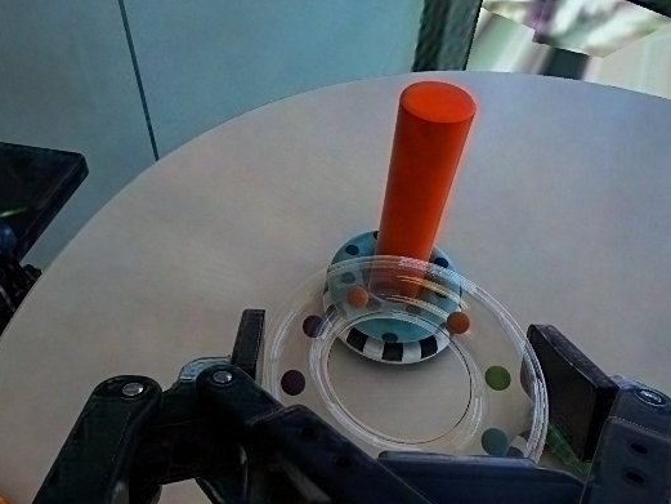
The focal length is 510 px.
1. Checking: how far is the surface at <246, 317> from my camera right now? Reply in plain English.
The depth is 15 cm.
2. From the camera's viewpoint, is the orange upright post located at <411, 192> closer in than the surface at <238, 469>? (Y/N)
N
3. Depth difference? the surface at <581, 83> vs. the surface at <170, 407>. Reply in plain English.
About 57 cm further away.
4. the depth at the surface at <573, 352>? Reply in plain English.
It's roughly 15 cm from the lens.
5. Compare the surface at <640, 471> with the surface at <555, 342>: which one is closer to the camera? Reply in plain English.
That's the surface at <640, 471>.
6. Estimate the true distance between the orange upright post located at <411, 192> and the surface at <246, 317>. Reply in plain English.
Looks like 17 cm.
7. How far apart are the surface at <581, 83> and the surface at <640, 471> in real space, point to point? Reply in plain English.
~70 cm
